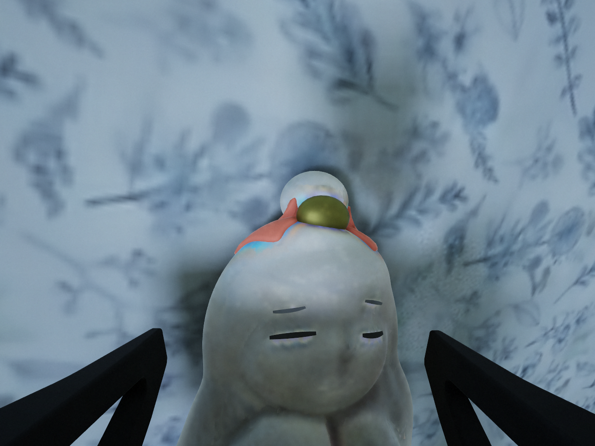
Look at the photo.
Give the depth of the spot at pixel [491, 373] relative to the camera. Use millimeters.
77 millimeters

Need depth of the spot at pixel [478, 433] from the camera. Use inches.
3.5 inches

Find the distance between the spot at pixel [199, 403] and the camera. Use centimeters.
10.7 centimeters

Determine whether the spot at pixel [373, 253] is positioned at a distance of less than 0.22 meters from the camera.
Yes

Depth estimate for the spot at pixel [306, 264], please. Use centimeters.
9.4 centimeters

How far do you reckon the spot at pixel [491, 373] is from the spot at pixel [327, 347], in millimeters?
39 millimeters

